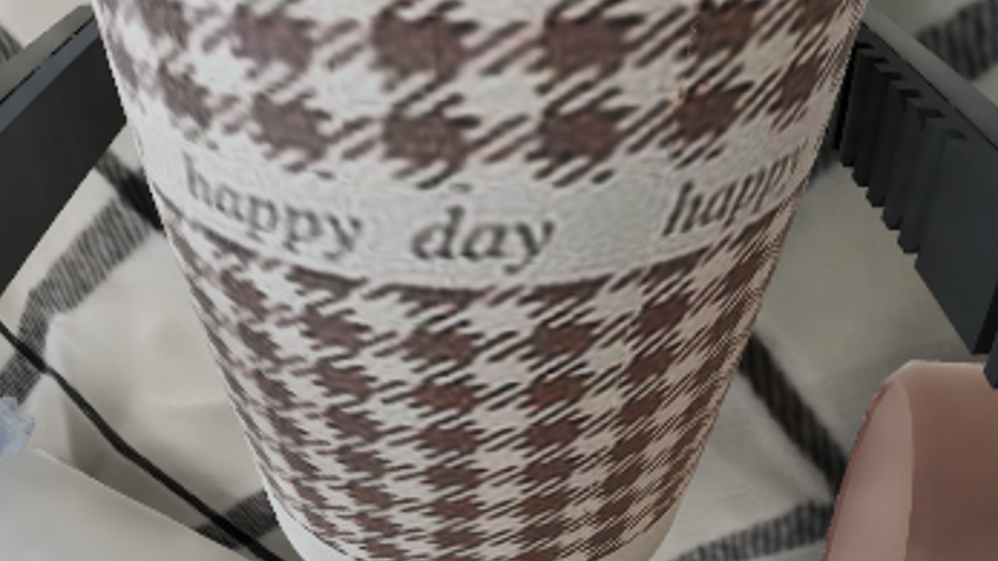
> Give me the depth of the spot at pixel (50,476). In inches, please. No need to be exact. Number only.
6
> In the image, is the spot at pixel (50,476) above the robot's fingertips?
no
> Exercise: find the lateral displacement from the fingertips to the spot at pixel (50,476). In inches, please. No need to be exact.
left: 3
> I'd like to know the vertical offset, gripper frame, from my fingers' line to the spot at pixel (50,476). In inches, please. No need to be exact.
down: 3
